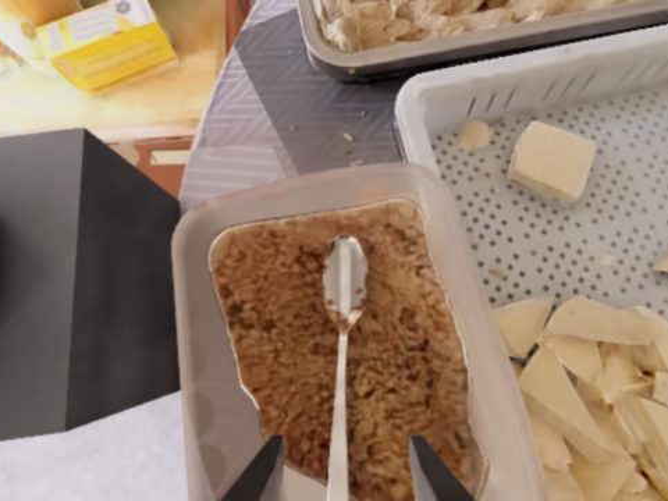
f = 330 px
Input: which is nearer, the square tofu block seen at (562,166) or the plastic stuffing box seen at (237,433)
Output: The nearer one is the plastic stuffing box.
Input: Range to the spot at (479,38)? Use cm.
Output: Around 23.5 cm.
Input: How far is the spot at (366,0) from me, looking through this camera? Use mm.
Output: The depth is 269 mm.
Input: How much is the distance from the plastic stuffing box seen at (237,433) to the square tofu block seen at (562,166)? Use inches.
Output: It comes to 11.0 in.
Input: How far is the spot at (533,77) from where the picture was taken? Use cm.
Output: It's roughly 23.0 cm from the lens.
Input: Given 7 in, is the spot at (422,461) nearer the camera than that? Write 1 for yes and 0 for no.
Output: 1
